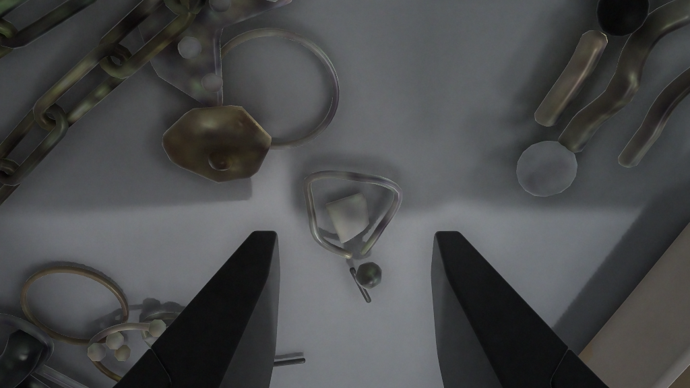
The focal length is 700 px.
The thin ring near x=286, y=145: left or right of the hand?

Left, as far as I can tell.

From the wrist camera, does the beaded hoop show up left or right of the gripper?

Confirmed: left.

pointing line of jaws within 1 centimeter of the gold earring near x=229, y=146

no

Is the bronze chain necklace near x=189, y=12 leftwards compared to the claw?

yes

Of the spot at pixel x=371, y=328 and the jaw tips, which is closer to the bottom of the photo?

The spot at pixel x=371, y=328 is closer to the bottom edge than the jaw tips.

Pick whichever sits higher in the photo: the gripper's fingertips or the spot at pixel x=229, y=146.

In the photo, the spot at pixel x=229, y=146 appears higher than the gripper's fingertips.

